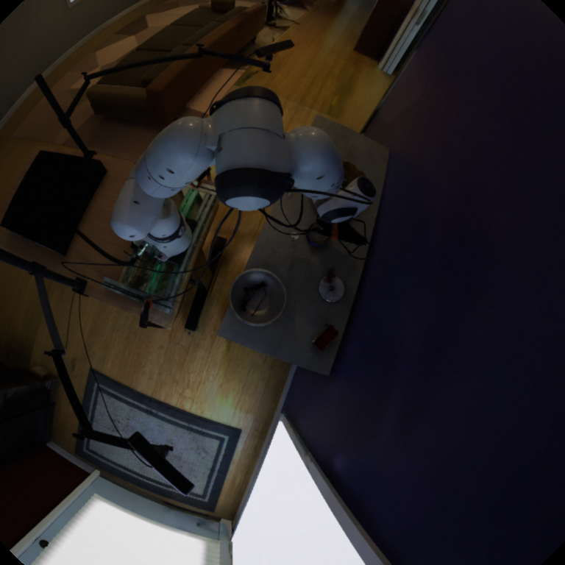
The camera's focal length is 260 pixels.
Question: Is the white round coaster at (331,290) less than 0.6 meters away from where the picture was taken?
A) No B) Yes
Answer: A) No

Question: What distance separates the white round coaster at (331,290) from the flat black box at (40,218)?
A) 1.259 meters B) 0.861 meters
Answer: A) 1.259 meters

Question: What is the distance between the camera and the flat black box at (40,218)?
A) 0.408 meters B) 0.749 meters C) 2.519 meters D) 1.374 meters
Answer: B) 0.749 meters

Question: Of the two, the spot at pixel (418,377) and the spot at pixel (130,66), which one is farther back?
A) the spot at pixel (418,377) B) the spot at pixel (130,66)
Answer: B) the spot at pixel (130,66)

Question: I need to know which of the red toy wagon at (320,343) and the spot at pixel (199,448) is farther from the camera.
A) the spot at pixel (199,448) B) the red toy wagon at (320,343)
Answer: A) the spot at pixel (199,448)

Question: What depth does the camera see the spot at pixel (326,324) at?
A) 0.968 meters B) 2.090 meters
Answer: A) 0.968 meters

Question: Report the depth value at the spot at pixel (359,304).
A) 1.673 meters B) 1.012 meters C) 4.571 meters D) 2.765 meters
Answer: B) 1.012 meters

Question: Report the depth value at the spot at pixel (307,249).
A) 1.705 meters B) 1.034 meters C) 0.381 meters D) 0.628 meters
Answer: B) 1.034 meters

